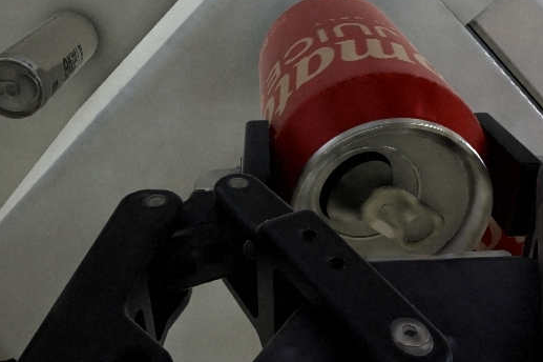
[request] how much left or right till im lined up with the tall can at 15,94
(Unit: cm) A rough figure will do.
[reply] 24 cm to the left
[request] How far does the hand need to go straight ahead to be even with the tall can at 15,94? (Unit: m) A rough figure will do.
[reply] roughly 0.27 m
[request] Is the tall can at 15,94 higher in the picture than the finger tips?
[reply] yes
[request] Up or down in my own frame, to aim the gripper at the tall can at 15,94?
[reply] down
